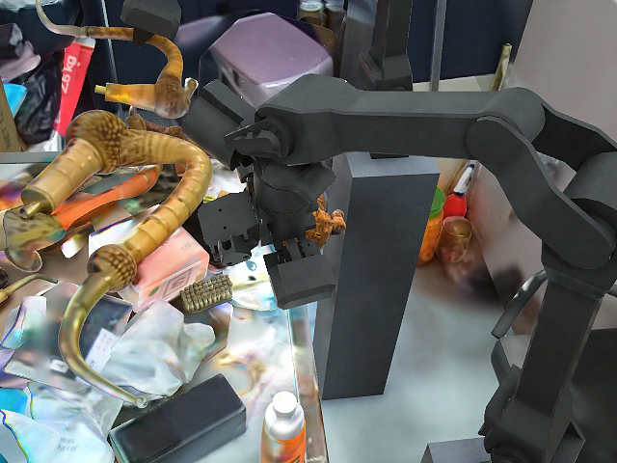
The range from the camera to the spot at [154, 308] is 31.7 inches.
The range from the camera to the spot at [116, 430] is 26.9 inches.
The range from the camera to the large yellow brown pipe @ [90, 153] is 36.5 inches.
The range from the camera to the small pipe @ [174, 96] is 32.4 inches.
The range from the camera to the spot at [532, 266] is 61.2 inches.
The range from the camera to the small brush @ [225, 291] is 33.5 inches.
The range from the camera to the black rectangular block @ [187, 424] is 27.3 inches.
